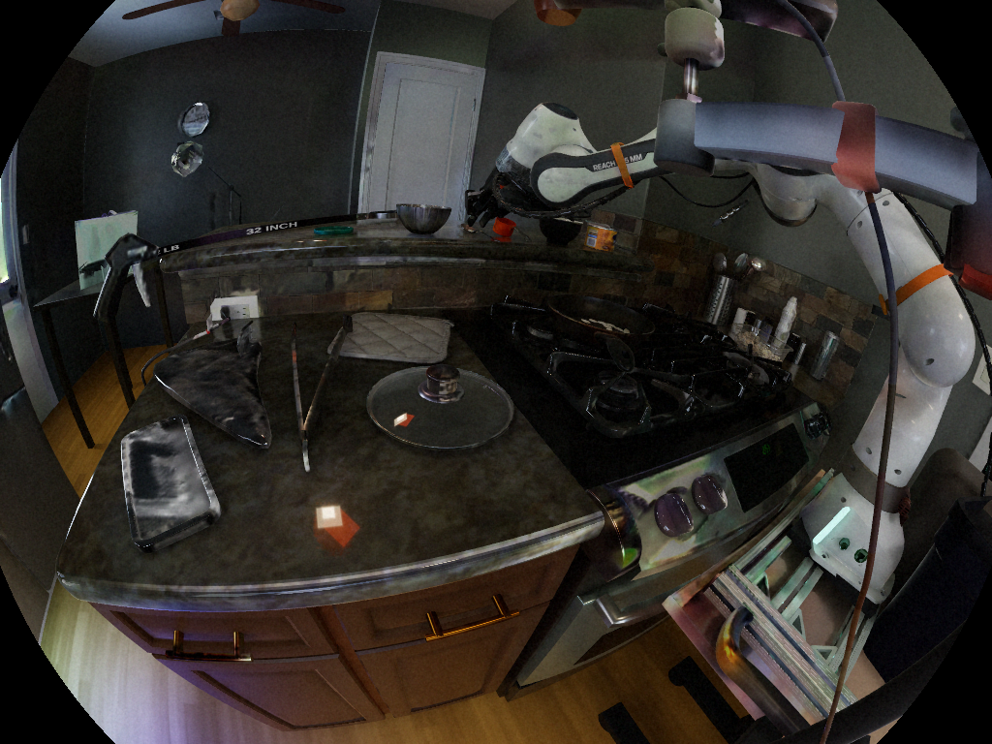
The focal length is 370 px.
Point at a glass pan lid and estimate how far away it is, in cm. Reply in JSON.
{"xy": [403, 407], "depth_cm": 42.6}
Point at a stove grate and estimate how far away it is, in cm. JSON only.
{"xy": [683, 413], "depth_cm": 48.6}
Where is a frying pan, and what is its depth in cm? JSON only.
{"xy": [639, 325], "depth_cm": 66.0}
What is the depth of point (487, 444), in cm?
42.0
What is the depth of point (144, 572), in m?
0.17
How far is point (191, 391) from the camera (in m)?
0.36
